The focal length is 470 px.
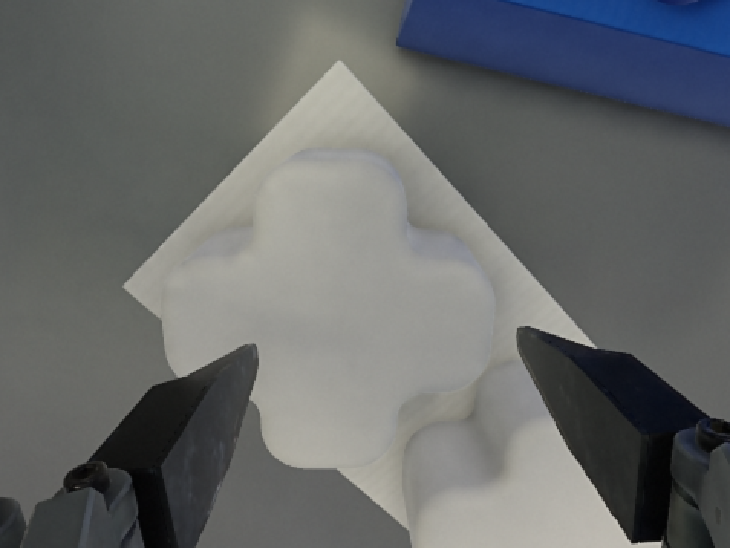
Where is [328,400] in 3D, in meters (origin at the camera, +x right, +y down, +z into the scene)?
(-0.015, 0.051, 0.193)

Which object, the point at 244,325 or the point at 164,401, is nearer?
the point at 164,401

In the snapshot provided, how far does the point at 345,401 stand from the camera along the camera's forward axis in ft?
0.635

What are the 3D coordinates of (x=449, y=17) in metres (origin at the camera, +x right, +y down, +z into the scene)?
(0.044, -0.132, 0.239)

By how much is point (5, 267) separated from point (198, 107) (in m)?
0.208

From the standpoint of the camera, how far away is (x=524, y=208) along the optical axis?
0.374 meters

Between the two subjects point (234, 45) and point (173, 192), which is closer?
point (234, 45)

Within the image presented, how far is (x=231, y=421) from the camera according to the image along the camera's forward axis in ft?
0.346

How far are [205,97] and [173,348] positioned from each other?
234 millimetres

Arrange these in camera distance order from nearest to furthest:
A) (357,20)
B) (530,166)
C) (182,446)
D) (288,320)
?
(182,446) < (288,320) < (357,20) < (530,166)

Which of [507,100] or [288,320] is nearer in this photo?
[288,320]

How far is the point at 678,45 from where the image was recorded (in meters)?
0.203

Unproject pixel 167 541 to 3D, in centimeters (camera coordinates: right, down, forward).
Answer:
(-3.1, 4.2, 7.5)

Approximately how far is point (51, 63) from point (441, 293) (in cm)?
34.5

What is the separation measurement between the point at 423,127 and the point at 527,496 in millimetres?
259

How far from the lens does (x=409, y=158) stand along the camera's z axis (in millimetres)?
217

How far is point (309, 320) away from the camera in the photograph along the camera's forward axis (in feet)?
0.601

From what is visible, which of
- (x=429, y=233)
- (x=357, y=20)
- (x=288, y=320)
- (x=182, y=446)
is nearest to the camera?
(x=182, y=446)

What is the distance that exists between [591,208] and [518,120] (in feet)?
0.309

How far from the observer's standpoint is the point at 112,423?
43.0 centimetres

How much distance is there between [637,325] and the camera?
0.402m

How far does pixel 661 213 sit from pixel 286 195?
0.339 meters

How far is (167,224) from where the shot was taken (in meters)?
0.379
